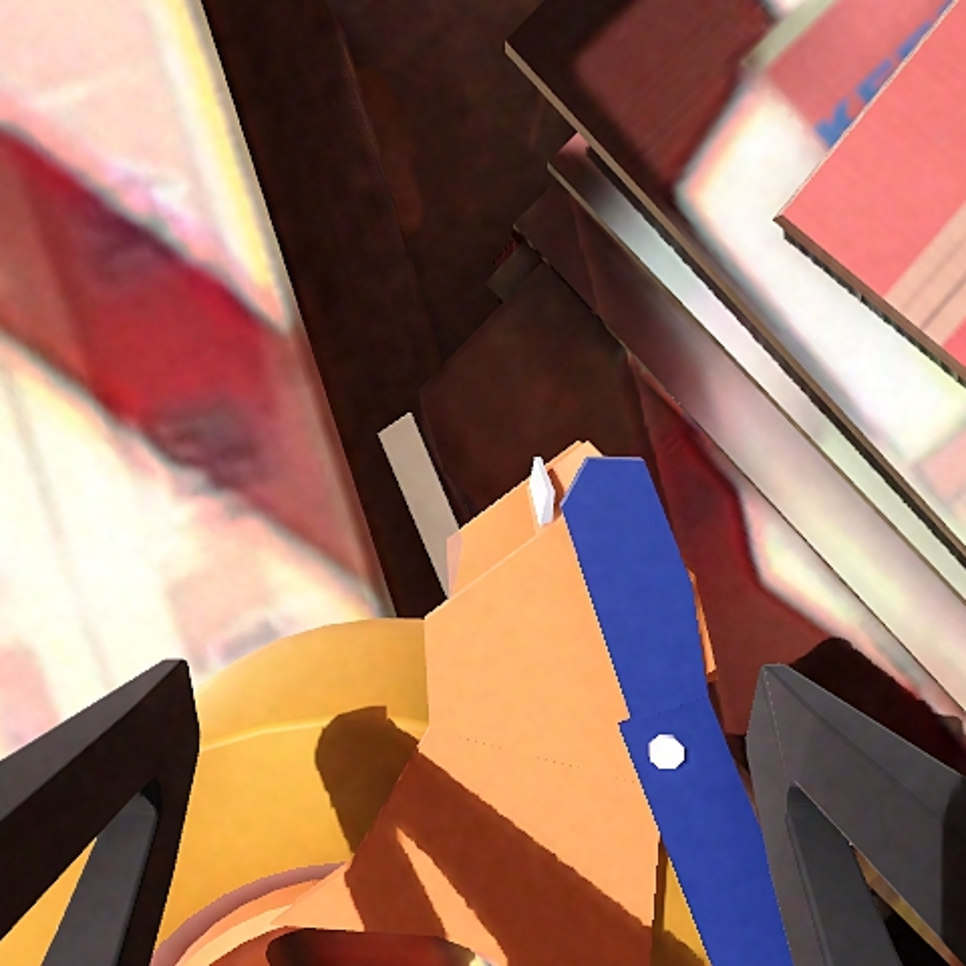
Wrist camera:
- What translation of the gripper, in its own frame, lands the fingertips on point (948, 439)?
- 13.6 cm right, then 3.2 cm down, then 14.7 cm forward
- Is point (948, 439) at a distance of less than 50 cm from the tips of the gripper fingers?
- yes
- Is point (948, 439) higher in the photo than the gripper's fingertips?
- yes
